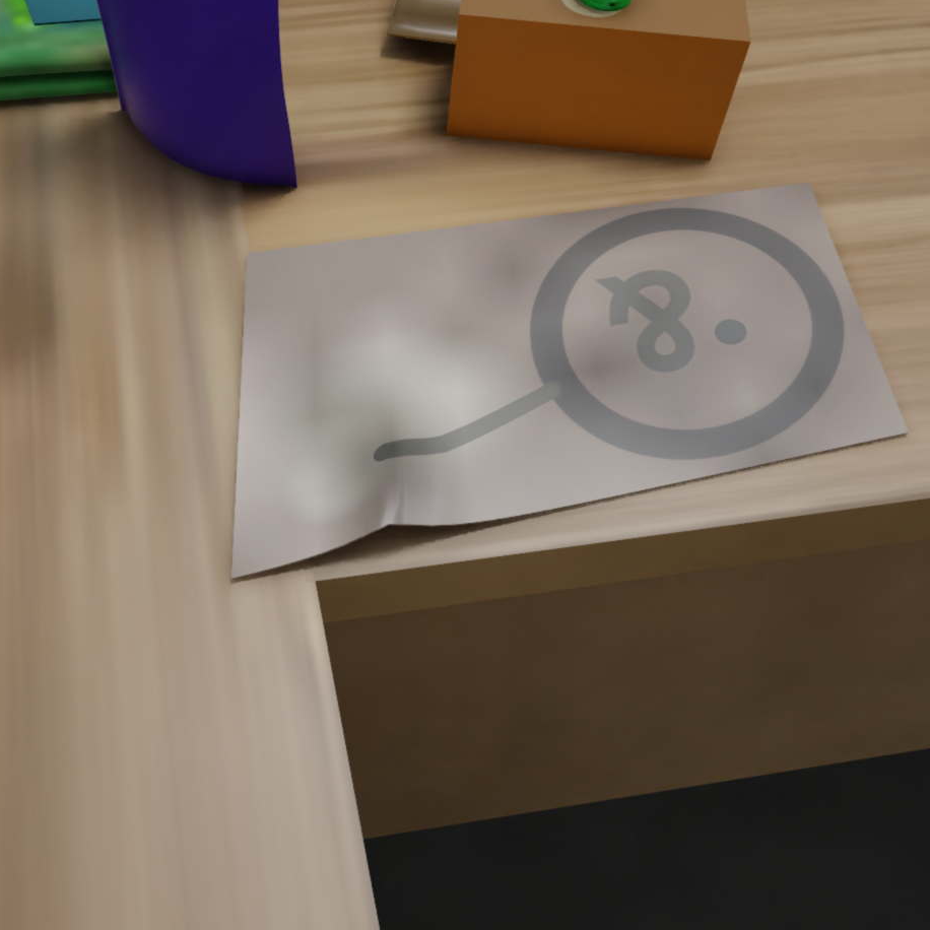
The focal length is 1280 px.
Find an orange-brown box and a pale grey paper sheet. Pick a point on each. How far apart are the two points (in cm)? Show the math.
Orange-brown box: at (693, 32), depth ~ 64.6 cm
Pale grey paper sheet: at (374, 353), depth ~ 60.6 cm
Gap in the image plane ~ 23.1 cm
Depth gap = 64.6 - 60.6 = 4.0 cm
Distance = sqrt(gap in the image plane**2 + depth gap**2) = sqrt(23.1**2 + 4.0**2) = 23.4 cm
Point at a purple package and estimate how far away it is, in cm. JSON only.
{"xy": [210, 74], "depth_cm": 63.0}
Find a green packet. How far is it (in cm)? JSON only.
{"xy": [0, 50], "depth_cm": 69.9}
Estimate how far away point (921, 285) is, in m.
0.648
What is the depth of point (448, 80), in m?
0.742
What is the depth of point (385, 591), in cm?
55.1
